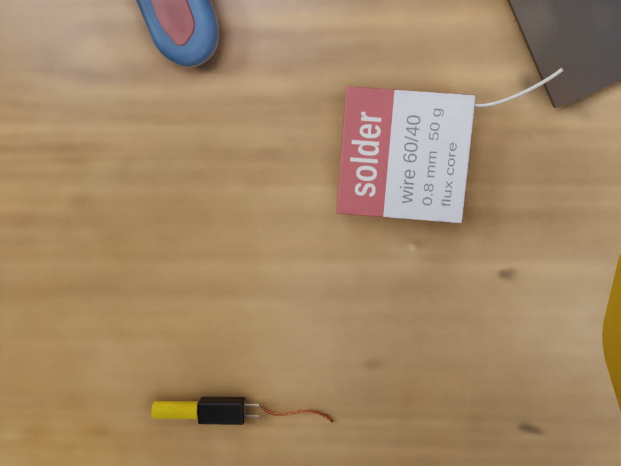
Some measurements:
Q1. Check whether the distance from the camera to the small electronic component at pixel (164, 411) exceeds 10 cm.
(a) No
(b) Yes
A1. (b) Yes

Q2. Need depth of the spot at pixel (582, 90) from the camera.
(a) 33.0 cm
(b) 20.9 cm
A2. (b) 20.9 cm

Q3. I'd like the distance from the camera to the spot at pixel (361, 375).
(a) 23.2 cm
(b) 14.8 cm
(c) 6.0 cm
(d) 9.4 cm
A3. (a) 23.2 cm

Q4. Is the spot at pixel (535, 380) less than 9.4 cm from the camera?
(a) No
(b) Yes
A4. (a) No

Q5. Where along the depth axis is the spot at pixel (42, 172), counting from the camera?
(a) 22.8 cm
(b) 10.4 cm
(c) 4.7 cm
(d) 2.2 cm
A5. (a) 22.8 cm

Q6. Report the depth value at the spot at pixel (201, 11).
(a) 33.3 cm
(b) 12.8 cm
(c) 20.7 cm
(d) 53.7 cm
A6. (c) 20.7 cm

